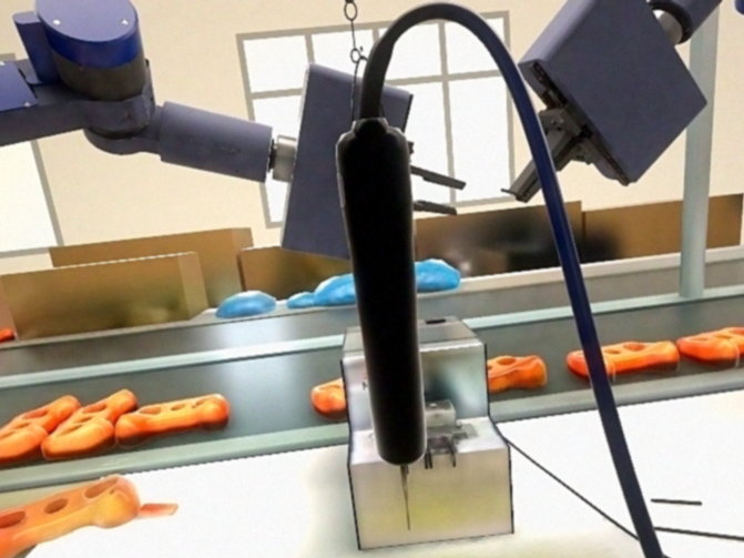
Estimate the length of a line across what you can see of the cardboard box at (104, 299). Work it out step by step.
True size: about 22.1 cm
Edges: (100, 262), (108, 329)
Size in pixels = sqrt((108 - 100)^2 + (329 - 262)^2) = 67 px
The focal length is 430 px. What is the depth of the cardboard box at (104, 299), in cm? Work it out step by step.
Distance from the camera = focal length * true size / size in pixels = 430 * 22.1 / 67 = 141.8 cm
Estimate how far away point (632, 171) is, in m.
0.39
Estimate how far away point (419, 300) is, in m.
1.39
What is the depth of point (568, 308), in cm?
102.5
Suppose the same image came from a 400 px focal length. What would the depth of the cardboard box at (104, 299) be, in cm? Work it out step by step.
Distance from the camera = focal length * true size / size in pixels = 400 * 22.1 / 67 = 131.9 cm
